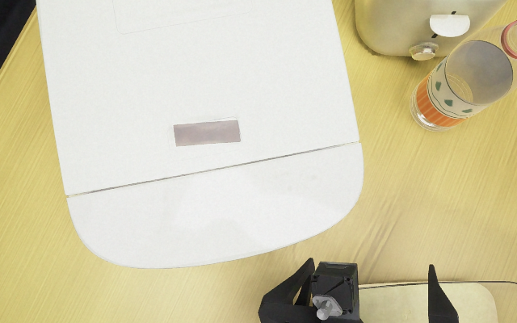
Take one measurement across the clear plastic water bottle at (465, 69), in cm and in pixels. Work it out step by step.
Actual size ≈ 6.1 cm
Endpoints: (453, 49), (487, 107)
Size in pixels = √((487 - 453)² + (107 - 49)²) = 67 px
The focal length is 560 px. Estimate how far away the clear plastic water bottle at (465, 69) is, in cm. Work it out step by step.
Distance from the camera = focal length × actual size / size in pixels = 560 × 6.1 / 67 = 51.0 cm
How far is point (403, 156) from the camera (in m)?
0.63
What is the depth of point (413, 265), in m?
0.61
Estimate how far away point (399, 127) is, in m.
0.64
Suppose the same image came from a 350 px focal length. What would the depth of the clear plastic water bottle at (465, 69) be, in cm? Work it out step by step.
Distance from the camera = focal length × actual size / size in pixels = 350 × 6.1 / 67 = 31.9 cm
